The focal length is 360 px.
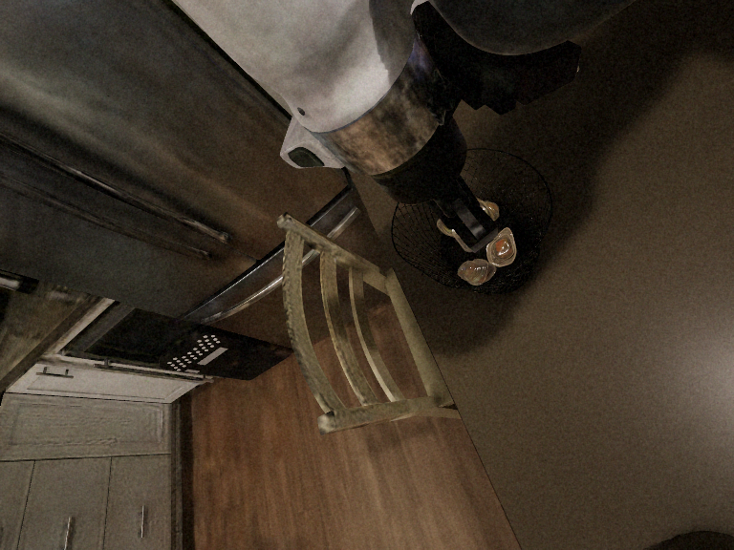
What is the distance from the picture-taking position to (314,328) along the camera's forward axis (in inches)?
66.00

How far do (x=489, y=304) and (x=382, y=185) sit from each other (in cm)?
29.0

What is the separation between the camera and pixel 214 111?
31.24 inches

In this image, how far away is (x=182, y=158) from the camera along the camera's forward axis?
84.6cm

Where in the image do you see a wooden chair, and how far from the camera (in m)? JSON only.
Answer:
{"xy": [327, 247], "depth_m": 0.832}

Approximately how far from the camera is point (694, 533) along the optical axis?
0.314 metres

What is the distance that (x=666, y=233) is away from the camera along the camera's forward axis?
41.0 centimetres

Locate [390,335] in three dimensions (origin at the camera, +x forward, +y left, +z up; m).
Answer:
(1.626, -0.105, -0.273)

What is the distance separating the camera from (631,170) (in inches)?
17.83

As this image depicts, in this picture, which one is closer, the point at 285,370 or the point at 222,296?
the point at 222,296

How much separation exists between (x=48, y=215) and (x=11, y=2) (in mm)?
456

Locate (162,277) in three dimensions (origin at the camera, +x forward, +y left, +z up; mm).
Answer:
(1138, 642, -8)

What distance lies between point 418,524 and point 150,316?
4.259ft

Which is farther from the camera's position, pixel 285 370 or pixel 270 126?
pixel 285 370

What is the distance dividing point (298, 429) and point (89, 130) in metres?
1.451

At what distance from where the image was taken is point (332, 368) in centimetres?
174.3

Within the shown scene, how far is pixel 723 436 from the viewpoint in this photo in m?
0.332

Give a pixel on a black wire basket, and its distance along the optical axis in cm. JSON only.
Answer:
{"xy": [504, 215], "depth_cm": 52.2}

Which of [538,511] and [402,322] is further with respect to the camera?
[402,322]
